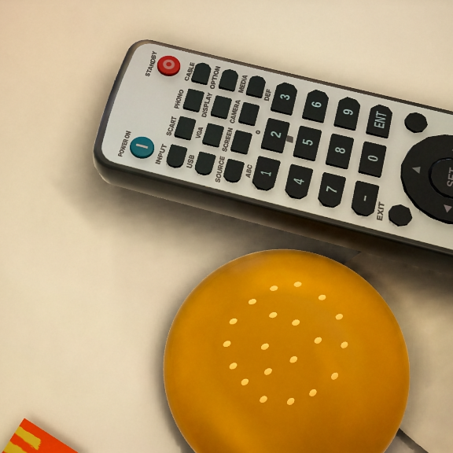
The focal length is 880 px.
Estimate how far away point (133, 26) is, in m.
0.306
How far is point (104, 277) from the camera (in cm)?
27.8
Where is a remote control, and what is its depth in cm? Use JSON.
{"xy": [213, 150], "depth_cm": 26.6}
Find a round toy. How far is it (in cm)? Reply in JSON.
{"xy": [255, 322], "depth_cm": 25.3}
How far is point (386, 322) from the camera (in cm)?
25.5
